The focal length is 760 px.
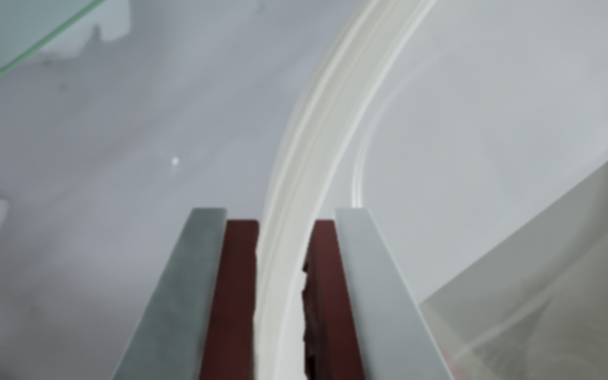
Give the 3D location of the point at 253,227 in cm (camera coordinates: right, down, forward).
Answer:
(-0.5, 0.3, 6.9)

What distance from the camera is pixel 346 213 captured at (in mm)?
71

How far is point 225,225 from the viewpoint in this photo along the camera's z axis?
0.069 m

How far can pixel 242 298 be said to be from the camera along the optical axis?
0.055 m

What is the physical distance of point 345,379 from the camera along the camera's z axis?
0.045 m

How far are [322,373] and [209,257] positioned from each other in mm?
16

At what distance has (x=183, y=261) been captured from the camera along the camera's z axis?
60mm

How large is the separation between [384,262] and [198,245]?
0.051 ft

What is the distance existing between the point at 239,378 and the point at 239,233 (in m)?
0.023

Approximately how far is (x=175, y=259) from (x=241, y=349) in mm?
14

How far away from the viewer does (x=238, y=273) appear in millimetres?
59

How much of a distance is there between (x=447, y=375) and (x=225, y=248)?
0.083ft

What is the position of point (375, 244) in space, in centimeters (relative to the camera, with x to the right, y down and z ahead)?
(0.6, 0.5, 6.4)

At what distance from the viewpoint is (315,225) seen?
6.9 centimetres

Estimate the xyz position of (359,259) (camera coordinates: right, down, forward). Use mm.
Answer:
(4, 6, 61)

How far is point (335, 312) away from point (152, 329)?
13 millimetres

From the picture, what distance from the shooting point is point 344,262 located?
61 mm

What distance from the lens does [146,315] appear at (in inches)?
2.02
